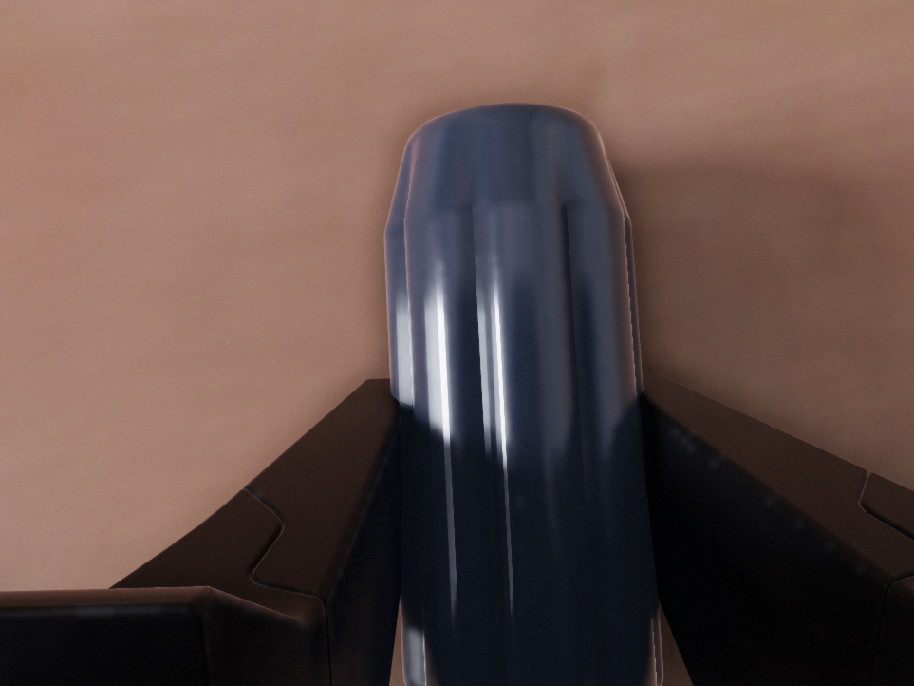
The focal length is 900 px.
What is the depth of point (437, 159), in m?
0.10
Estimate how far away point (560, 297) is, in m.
0.09
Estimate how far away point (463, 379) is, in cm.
8.9
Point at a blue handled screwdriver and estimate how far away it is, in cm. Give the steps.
Pixel: (489, 383)
Opposite edges: (402, 488), (645, 478)
Span in pixels = √((645 − 402)² + (488 − 478)²) = 243 px
Actual span ≈ 2.5 cm
Distance from the camera = focal length × actual span / span in pixels = 900 × 2.5 / 243 = 9.3 cm
